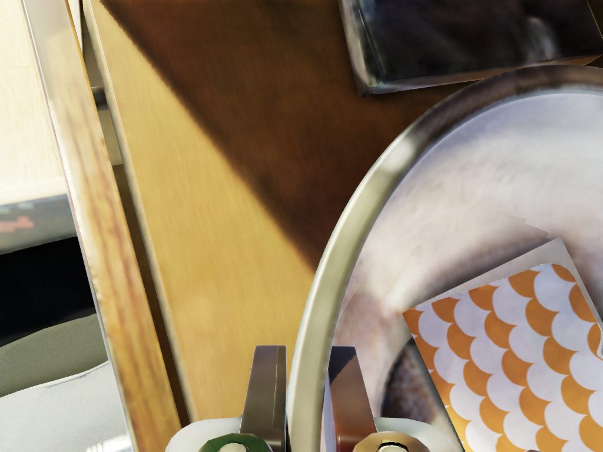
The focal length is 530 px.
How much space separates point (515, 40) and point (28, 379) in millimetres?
369

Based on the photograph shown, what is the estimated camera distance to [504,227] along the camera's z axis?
0.631 ft

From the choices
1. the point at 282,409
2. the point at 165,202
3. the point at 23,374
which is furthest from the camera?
the point at 23,374

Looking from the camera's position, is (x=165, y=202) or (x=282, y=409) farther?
(x=165, y=202)

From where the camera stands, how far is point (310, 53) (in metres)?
0.214

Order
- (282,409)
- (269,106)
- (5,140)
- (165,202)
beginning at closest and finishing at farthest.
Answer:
(282,409) → (165,202) → (269,106) → (5,140)

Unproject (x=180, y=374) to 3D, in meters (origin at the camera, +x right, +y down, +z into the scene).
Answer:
(-0.041, 0.050, 0.179)

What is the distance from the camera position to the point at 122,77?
0.185 m

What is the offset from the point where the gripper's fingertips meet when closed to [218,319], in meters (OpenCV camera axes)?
(-0.029, -0.005, 0.056)

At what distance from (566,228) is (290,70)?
0.393 feet

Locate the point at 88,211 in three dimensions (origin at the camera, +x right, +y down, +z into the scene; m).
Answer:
(-0.072, -0.005, 0.180)

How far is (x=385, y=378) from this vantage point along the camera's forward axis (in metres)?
0.179

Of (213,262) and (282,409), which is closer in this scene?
(282,409)

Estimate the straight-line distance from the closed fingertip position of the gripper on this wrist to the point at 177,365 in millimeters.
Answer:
75

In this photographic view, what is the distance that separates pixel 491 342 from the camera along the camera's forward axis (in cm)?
16.8

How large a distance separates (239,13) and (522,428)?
0.586ft

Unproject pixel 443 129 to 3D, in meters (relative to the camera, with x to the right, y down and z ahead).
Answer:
(0.032, -0.022, 0.119)

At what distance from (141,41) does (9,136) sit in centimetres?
120.6

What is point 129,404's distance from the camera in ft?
0.556

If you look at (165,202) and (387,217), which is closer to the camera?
(387,217)

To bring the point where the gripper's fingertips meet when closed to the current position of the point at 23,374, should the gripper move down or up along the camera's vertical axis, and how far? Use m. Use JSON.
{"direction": "down", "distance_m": 0.067}

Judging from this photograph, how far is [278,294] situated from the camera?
185 millimetres

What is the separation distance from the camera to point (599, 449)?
0.525 feet

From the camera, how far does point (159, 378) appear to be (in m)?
0.174

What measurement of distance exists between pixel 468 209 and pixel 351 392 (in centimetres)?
10.5

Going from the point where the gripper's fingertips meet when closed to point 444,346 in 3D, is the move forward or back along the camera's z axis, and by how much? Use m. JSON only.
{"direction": "forward", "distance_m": 0.056}
